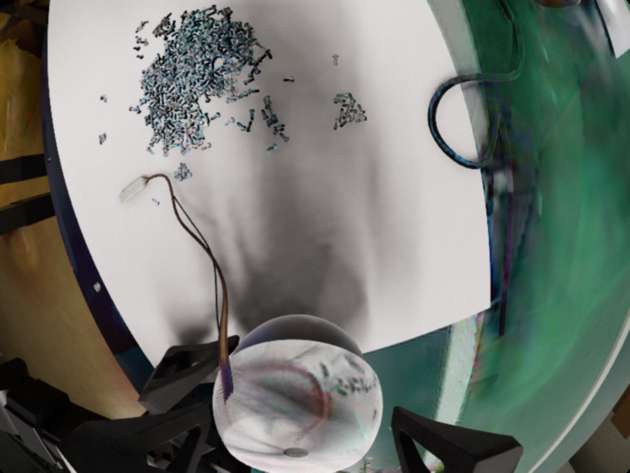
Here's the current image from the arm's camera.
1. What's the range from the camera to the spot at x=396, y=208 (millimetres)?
182 millimetres
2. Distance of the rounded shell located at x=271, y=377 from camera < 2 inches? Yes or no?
no
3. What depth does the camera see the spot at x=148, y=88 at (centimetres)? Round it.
15 centimetres
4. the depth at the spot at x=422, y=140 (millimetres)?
168 millimetres
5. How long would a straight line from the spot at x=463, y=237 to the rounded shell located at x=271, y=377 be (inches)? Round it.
7 inches
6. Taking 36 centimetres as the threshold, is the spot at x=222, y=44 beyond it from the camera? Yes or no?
no
